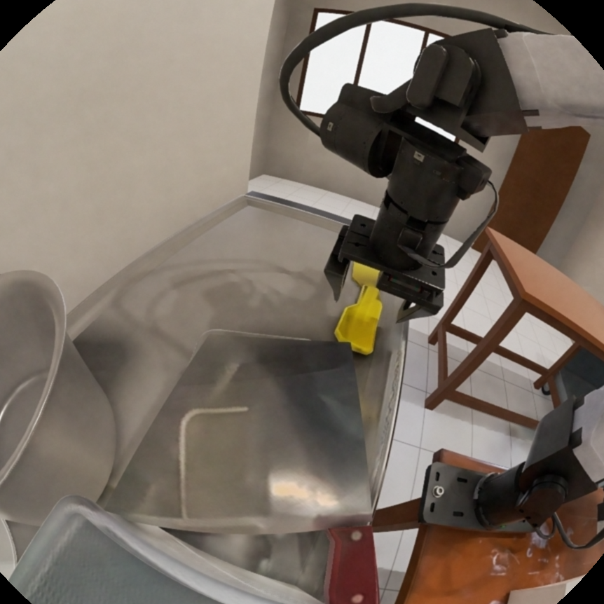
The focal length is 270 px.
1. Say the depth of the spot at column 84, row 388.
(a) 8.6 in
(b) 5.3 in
b
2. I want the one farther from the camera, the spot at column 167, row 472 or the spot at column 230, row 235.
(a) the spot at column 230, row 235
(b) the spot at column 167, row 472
a
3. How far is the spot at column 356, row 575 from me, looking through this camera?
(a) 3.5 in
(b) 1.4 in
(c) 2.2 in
a
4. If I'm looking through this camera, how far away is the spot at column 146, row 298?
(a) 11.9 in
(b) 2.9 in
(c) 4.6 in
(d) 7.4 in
a
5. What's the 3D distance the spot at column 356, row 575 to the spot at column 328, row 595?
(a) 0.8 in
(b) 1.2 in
a
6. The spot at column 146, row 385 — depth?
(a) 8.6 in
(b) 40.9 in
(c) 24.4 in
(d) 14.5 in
a
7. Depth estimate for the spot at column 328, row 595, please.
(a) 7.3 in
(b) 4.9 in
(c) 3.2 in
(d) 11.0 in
c
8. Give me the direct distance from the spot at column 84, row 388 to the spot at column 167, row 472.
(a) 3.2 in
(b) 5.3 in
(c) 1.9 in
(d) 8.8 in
a
